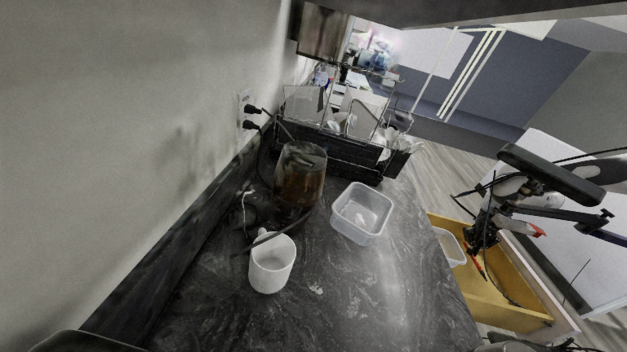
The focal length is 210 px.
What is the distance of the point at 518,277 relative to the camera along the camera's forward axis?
0.683 m

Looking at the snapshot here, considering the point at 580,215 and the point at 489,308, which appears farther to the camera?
the point at 489,308

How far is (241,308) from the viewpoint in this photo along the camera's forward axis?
1.168 feet

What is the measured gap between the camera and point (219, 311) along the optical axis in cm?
34.5

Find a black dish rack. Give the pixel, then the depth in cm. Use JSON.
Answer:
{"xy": [342, 154], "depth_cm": 69.7}

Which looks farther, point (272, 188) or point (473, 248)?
point (473, 248)

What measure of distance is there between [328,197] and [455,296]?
387 millimetres

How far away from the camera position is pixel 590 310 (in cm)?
157.1

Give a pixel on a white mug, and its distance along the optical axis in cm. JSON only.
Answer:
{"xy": [276, 266], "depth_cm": 42.3}

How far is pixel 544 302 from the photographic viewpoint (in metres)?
0.607

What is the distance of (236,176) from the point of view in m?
0.519

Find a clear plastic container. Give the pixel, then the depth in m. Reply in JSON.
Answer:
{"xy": [375, 213], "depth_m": 0.635}

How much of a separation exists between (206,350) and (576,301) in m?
2.737

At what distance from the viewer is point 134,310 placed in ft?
0.885

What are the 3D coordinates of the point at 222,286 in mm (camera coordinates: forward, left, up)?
(376, 165, -201)

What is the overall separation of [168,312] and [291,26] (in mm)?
795

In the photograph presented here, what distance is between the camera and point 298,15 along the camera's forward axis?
0.650 meters

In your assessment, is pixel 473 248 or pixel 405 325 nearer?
pixel 405 325

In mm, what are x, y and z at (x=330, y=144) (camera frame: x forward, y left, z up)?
(682, -55, 103)

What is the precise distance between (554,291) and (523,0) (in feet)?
8.967
